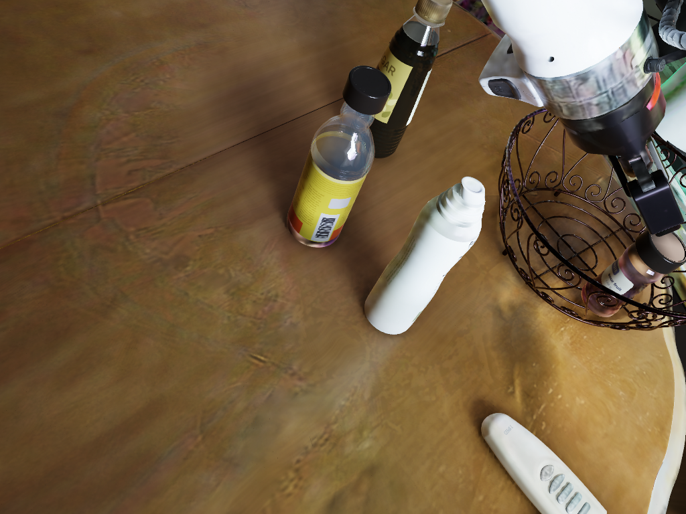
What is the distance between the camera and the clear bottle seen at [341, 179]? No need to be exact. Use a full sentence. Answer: By my estimate, the clear bottle seen at [341, 179] is 0.57 m from the camera.
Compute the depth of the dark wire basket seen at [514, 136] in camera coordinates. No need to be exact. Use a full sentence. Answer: In camera coordinates, the dark wire basket seen at [514, 136] has a depth of 0.71 m.
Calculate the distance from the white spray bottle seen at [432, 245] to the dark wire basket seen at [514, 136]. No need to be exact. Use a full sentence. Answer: The direct distance between the white spray bottle seen at [432, 245] and the dark wire basket seen at [514, 136] works out to 0.27 m.
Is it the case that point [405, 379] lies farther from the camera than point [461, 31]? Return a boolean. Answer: False
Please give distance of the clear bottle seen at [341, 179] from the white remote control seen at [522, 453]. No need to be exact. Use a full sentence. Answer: Measured in 3D, the distance from the clear bottle seen at [341, 179] to the white remote control seen at [522, 453] is 0.30 m.
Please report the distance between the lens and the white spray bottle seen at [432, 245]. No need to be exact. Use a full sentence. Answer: In camera coordinates, the white spray bottle seen at [432, 245] has a depth of 0.51 m.
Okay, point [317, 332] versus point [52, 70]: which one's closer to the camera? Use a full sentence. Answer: Between point [52, 70] and point [317, 332], the nearer to the camera turns out to be point [317, 332].
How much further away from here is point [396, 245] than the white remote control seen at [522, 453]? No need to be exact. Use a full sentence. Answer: The depth gap between the white remote control seen at [522, 453] and the farther point [396, 245] is 0.13 m.
